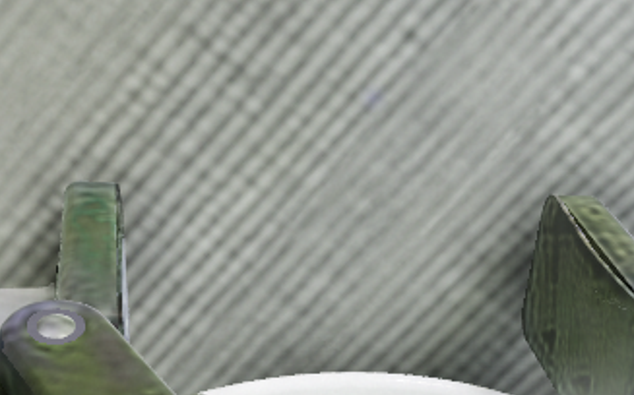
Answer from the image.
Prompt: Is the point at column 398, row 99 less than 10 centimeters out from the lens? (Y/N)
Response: N

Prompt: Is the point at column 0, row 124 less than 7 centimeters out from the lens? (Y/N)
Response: N

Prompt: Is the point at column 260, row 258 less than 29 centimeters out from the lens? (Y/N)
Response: Y

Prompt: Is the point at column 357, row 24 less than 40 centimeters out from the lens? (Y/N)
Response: Y

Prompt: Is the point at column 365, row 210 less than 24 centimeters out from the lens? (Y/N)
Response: Y

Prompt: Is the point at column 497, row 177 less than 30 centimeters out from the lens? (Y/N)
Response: Y

